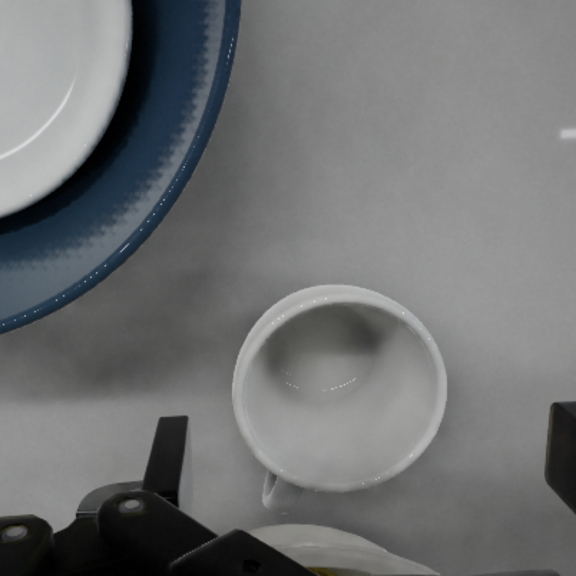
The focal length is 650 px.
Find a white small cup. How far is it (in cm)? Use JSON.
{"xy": [327, 380], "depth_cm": 23.5}
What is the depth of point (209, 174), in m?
0.220
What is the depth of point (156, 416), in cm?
24.3
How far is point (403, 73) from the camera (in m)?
0.213
